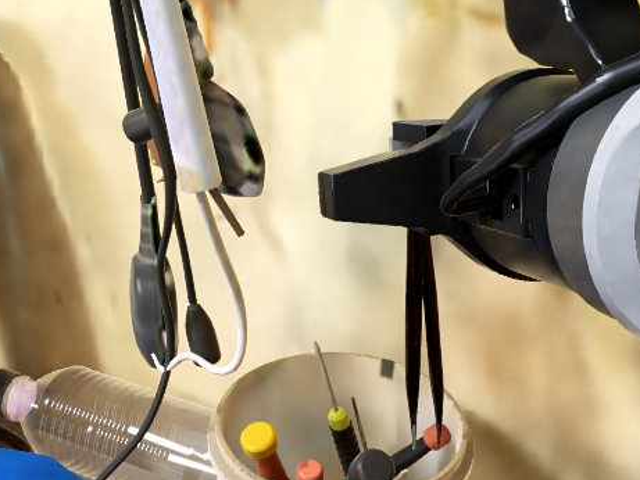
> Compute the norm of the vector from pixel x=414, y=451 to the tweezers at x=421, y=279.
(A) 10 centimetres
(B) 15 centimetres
A
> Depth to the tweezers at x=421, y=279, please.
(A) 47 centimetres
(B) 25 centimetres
A
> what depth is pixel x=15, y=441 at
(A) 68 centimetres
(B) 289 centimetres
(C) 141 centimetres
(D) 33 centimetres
A
